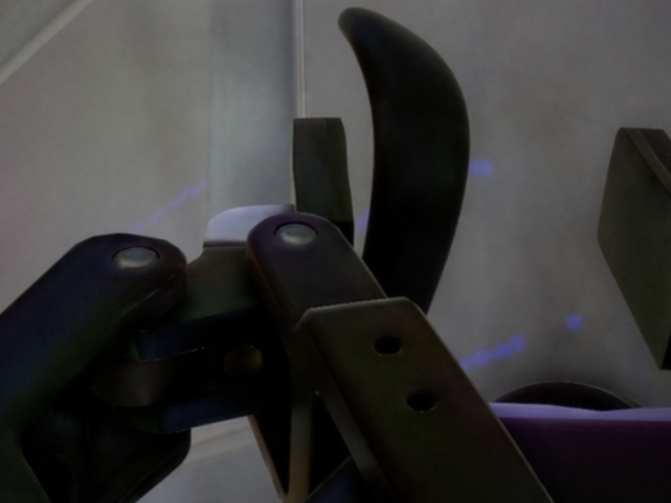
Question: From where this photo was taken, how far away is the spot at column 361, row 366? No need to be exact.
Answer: ~9cm

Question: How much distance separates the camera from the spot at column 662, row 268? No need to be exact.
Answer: ~15cm

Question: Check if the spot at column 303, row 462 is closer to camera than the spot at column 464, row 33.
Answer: Yes

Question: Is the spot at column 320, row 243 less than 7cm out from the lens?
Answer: No

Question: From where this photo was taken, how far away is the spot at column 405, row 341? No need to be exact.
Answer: ~10cm

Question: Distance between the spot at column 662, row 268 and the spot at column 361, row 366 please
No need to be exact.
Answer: ~7cm

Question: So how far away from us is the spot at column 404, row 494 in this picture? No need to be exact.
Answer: ~8cm

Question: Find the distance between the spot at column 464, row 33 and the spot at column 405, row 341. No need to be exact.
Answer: ~17cm

